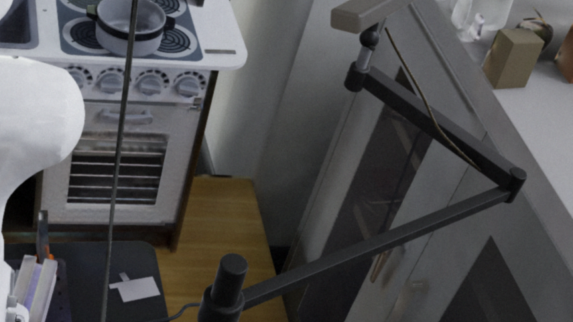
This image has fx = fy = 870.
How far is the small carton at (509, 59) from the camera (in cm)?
137.1
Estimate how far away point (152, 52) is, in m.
1.56
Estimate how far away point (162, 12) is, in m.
1.57
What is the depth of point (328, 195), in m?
1.95
